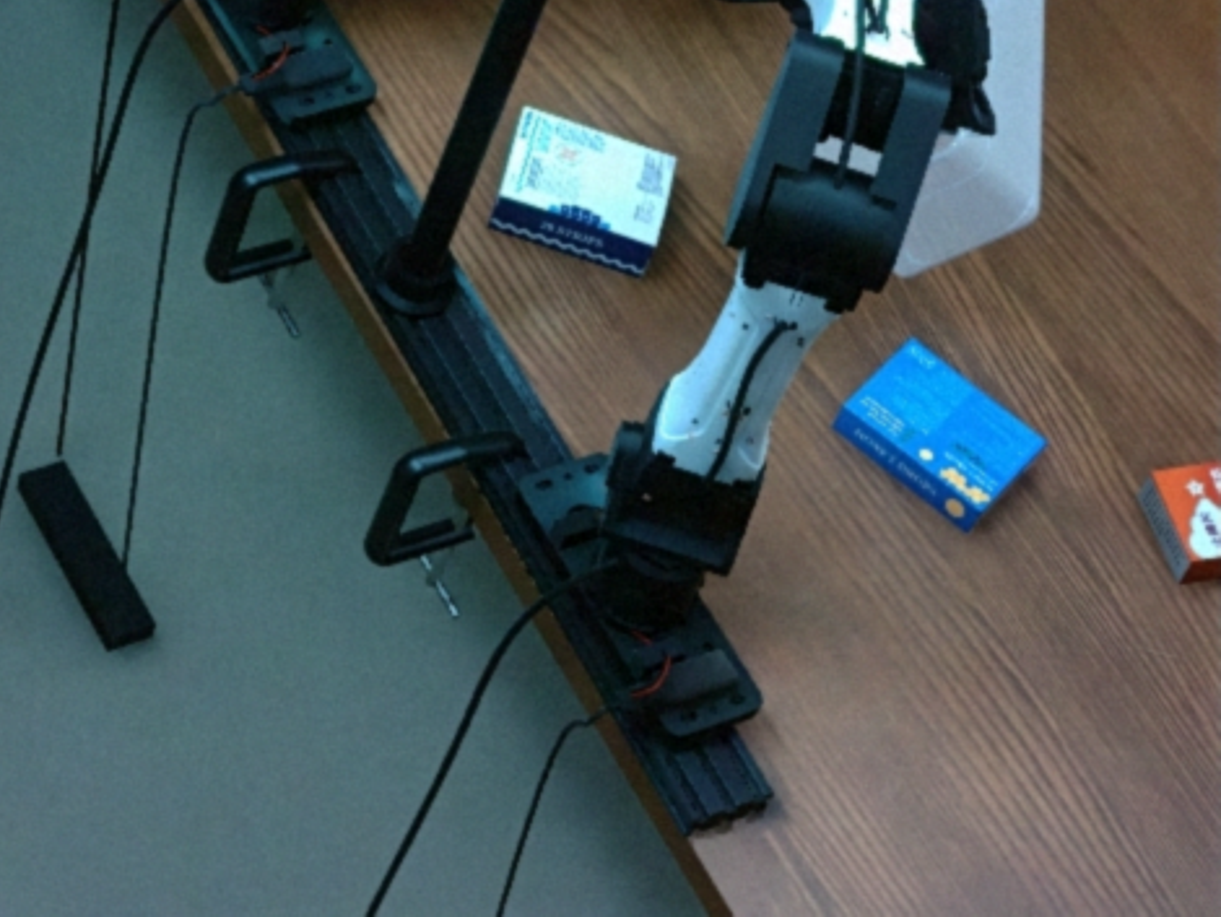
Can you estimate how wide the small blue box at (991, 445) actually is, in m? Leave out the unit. 0.11
